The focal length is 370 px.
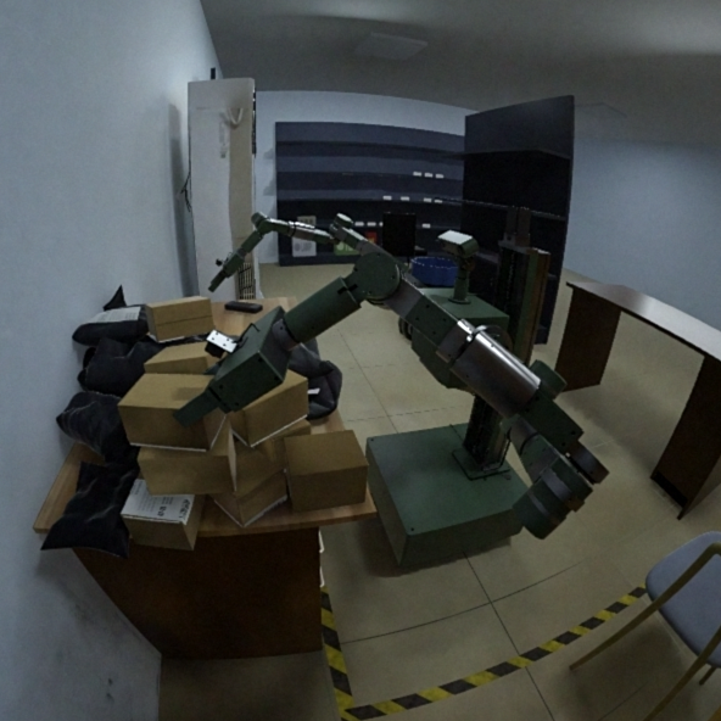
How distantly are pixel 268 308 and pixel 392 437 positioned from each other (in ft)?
2.357

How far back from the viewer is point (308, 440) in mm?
577

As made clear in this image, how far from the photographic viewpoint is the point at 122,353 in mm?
679

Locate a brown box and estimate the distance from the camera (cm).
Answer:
(147, 406), 41.7 cm

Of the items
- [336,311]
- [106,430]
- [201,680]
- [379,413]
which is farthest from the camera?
[379,413]

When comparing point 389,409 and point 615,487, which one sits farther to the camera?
point 389,409

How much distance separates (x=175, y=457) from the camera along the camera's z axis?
0.435m

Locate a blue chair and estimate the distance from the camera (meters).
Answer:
[696, 565], 0.460 meters

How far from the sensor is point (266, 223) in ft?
3.948

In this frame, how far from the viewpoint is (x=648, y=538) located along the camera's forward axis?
1206mm

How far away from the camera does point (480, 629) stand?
958mm

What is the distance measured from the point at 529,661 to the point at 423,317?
1.172m

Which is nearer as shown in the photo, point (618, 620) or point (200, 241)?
point (618, 620)

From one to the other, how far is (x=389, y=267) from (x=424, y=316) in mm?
67

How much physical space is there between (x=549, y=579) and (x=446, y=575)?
0.414 metres

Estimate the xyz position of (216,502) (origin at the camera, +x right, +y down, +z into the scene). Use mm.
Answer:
(-230, 231, 540)

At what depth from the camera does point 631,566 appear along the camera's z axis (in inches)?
43.06

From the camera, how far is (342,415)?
2.065 metres

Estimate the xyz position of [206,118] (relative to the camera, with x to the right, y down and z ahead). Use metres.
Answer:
(-0.711, -1.175, 1.422)

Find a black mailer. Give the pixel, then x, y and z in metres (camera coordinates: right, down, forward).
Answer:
(104, 506), at (-0.400, 0.232, 0.457)
